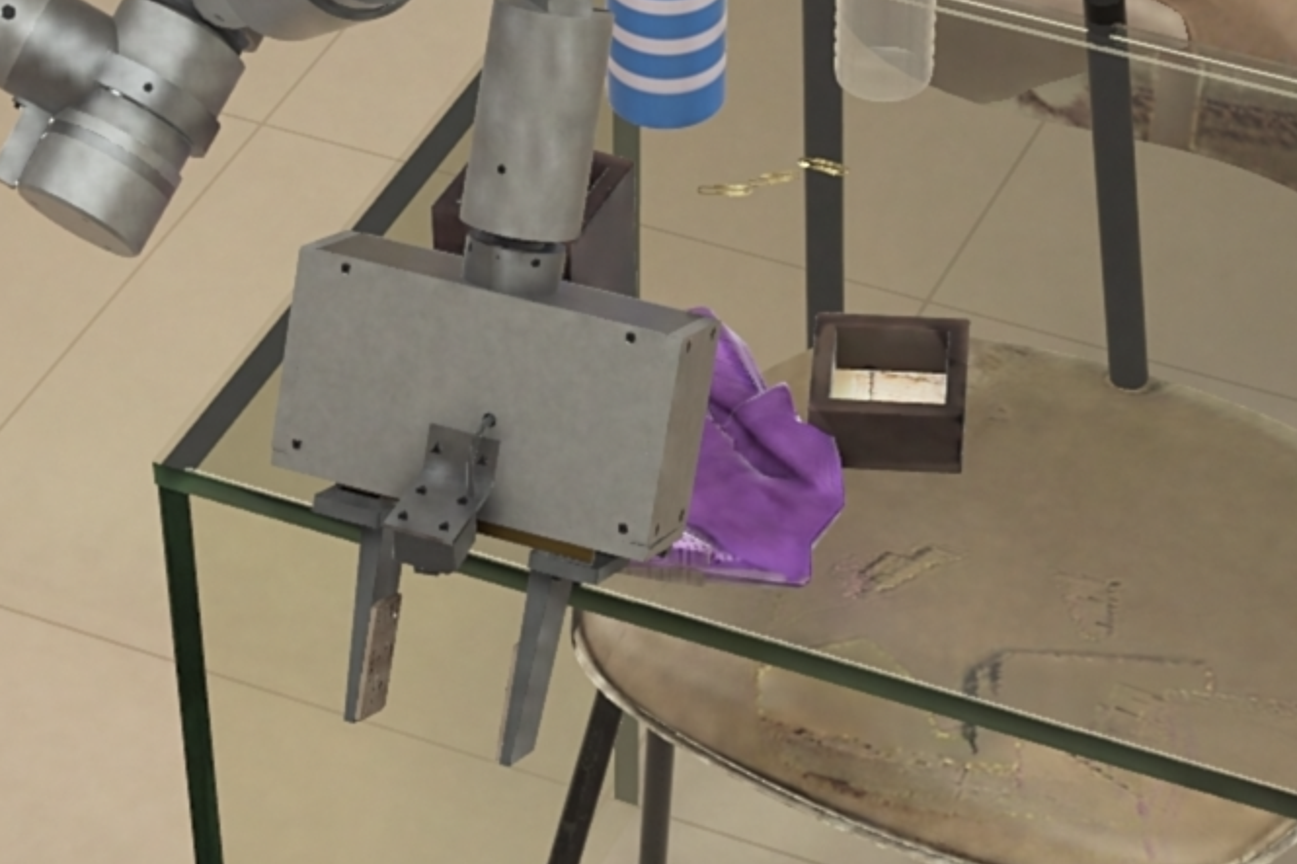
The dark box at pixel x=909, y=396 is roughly 0.08 m across.
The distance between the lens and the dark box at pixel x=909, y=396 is 2.18 m.
